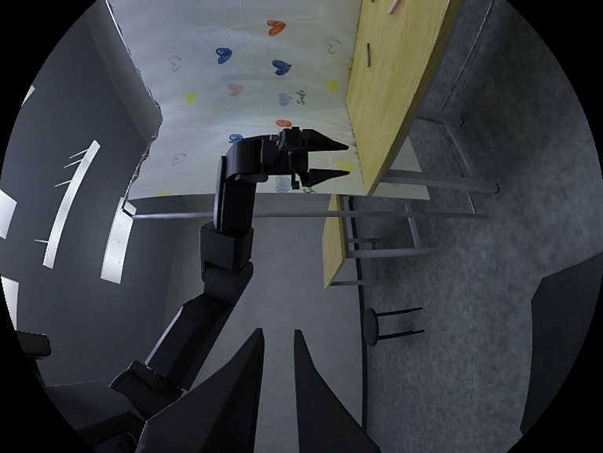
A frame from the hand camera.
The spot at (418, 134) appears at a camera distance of 144.2 cm.
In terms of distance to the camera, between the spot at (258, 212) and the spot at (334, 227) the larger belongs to the spot at (334, 227).
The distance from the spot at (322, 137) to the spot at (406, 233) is 175.2 cm.
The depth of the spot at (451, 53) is 77.6 cm.
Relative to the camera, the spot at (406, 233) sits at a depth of 179.1 cm.
